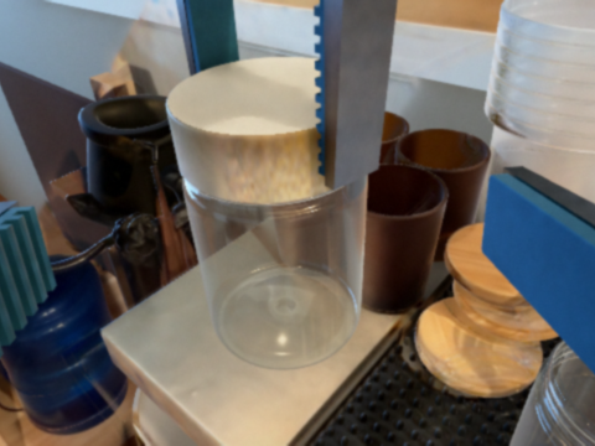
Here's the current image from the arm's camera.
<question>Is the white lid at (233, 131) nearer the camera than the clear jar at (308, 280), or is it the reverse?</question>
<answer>the white lid</answer>
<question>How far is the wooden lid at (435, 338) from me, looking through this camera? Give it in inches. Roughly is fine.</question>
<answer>~12 inches</answer>
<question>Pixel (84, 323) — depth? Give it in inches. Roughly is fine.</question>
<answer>~41 inches</answer>
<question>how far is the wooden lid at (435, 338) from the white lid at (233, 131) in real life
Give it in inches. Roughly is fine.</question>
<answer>~9 inches</answer>
